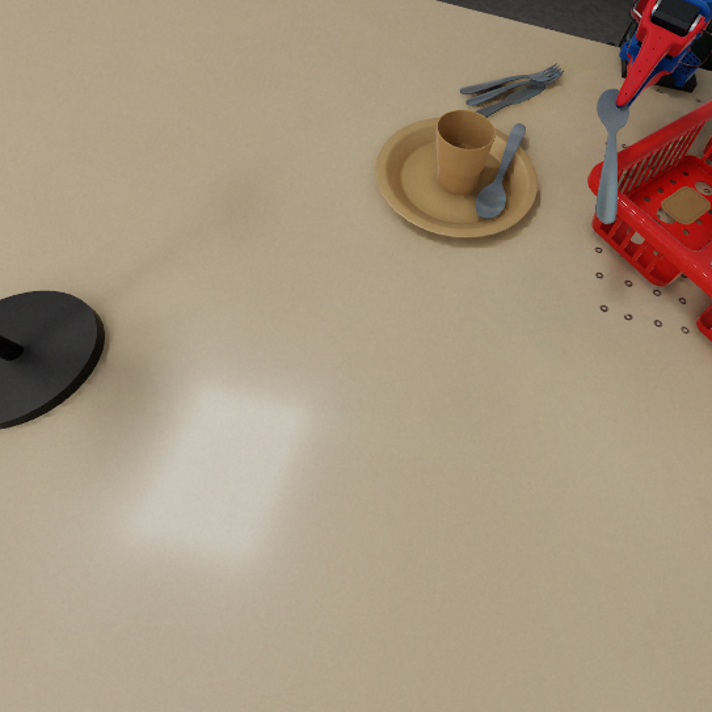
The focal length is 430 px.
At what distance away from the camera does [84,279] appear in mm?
404

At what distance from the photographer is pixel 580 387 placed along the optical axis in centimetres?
31.7

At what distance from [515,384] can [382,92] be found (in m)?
0.377

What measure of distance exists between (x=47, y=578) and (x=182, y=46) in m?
0.532

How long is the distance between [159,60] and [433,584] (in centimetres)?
59.7

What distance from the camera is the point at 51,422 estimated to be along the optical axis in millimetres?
364

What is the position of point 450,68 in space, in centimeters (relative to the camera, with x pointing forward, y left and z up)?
(46.8, -12.8, 37.5)

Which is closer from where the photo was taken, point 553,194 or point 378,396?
point 378,396

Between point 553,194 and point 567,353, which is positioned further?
point 553,194

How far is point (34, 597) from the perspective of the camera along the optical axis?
32.9cm

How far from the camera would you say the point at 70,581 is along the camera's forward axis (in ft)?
1.078

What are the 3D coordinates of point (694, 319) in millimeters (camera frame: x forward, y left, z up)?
(320, -312, 33)

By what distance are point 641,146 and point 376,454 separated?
353 millimetres

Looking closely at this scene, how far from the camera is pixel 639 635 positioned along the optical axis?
266mm

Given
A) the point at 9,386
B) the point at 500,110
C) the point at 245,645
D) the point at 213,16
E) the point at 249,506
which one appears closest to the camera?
the point at 245,645

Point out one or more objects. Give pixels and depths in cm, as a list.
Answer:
- grey spoon (609, 109): 28.0 cm
- light brown cup (466, 156): 33.4 cm

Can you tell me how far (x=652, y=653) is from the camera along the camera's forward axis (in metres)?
0.262

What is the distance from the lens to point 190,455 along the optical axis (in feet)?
1.127
